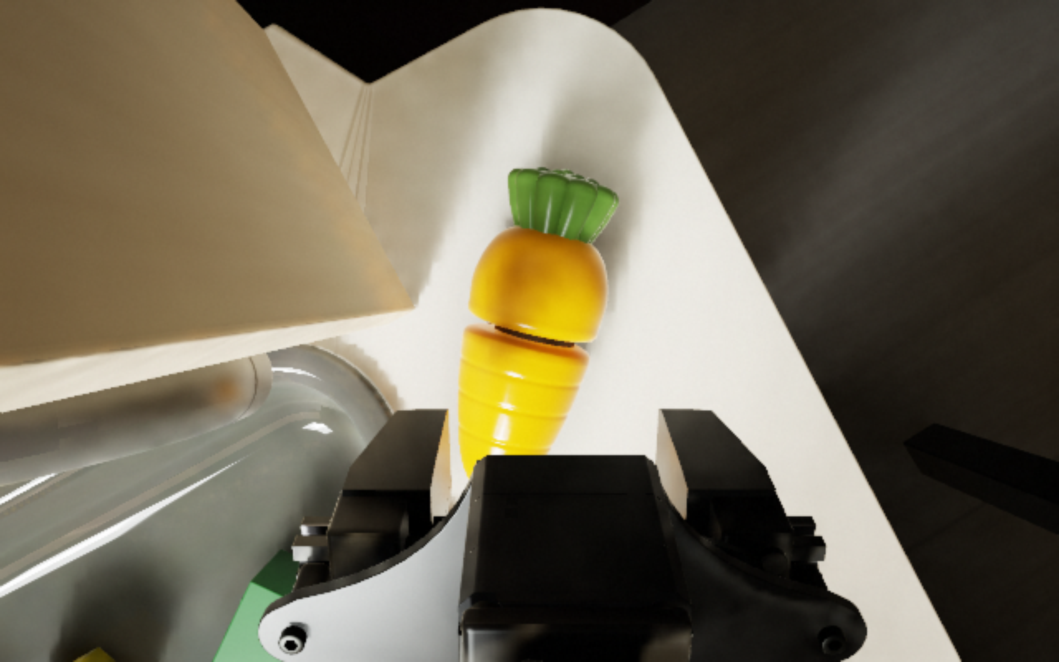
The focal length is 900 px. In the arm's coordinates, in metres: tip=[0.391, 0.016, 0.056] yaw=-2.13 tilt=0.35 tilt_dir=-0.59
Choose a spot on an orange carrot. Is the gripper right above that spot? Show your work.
Orange carrot: at (536, 368)
Spot straight below the gripper: (548, 424)
Error right in the image ~ -0.004 m
Error up in the image ~ 0.016 m
Image right, in the arm's axes = (cos(yaw), sin(yaw)) = (cos(-2.13), sin(-2.13)) = (-0.531, -0.848)
Image up, in the arm's axes = (-sin(yaw), cos(yaw)) = (0.848, -0.531)
Move = error right * image right + error up * image up = -0.004 * (-0.531, -0.848) + 0.016 * (0.848, -0.531) = (0.016, -0.005) m
Target = tip + move = (0.391, 0.016) + (0.016, -0.005) = (0.407, 0.011) m
Distance to move = sqrt(0.016**2 + (-0.005)**2) = 0.017 m
Lined up (within 0.02 m)? 0.017 < 0.02, so yes
